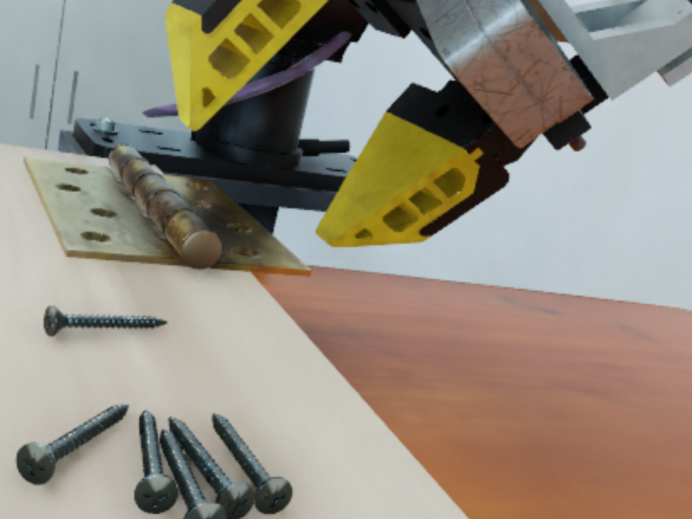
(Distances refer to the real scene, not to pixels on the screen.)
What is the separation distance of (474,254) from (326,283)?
1.24m

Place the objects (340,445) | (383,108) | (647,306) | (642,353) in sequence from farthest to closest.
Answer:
(383,108), (647,306), (642,353), (340,445)

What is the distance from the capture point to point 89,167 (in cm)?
31.3

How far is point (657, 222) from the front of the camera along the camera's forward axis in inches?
48.50

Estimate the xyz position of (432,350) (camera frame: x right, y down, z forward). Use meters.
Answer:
(0.034, 0.036, 0.327)

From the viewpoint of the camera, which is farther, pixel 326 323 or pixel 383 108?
pixel 383 108

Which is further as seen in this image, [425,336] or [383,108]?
[383,108]

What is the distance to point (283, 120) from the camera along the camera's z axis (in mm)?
479

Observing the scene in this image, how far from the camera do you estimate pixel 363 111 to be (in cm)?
198.4

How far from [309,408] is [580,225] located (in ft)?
4.10

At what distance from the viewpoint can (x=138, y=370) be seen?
17.0 cm

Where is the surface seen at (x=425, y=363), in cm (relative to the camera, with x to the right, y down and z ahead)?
(3.0, 3.9, 31.2)

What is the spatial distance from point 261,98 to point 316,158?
8.3 centimetres

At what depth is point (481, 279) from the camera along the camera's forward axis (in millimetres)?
1567

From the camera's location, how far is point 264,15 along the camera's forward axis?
0.828ft

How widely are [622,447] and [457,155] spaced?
115 mm

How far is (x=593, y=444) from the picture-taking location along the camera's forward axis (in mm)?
283
